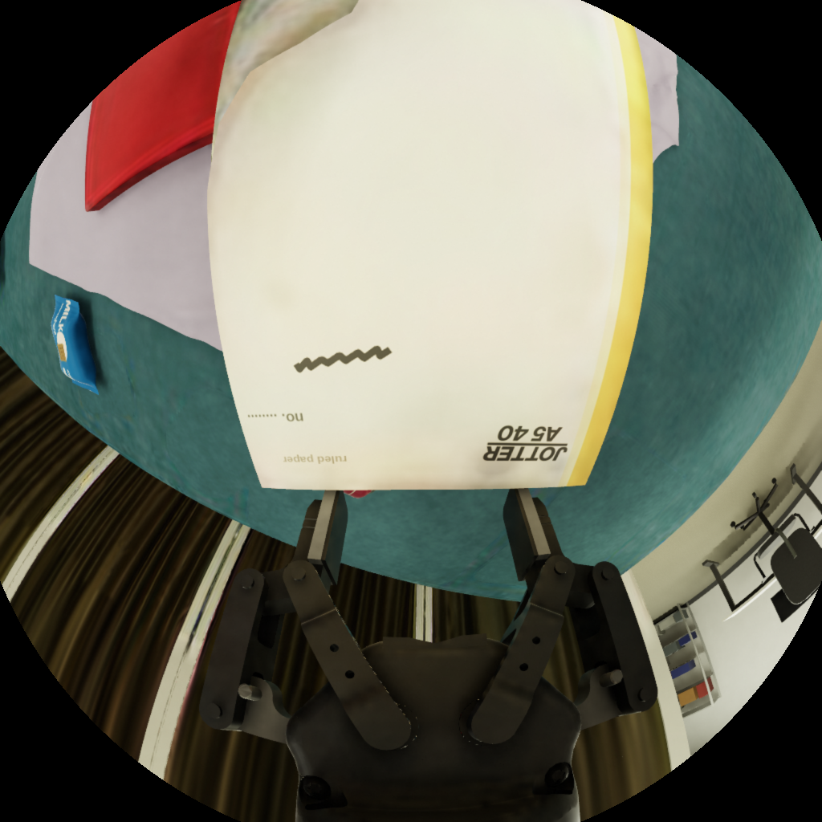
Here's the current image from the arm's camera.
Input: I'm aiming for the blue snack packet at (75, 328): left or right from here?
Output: left
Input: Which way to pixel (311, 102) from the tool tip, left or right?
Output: left
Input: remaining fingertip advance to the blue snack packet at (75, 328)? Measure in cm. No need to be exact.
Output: 8
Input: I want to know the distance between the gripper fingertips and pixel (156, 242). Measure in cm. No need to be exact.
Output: 26
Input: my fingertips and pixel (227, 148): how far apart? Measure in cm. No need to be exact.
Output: 16
